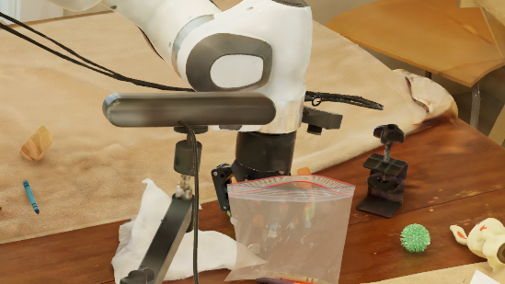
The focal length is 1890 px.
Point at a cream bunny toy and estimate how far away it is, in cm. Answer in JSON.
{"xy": [484, 235], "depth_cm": 250.0}
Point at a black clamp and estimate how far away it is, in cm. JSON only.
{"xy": [387, 198], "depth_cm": 266.0}
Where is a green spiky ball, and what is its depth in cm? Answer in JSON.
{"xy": [416, 243], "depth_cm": 252.4}
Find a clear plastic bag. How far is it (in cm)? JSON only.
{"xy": [274, 214], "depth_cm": 234.7}
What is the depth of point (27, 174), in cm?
259.8
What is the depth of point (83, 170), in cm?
263.8
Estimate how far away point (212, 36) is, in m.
2.299
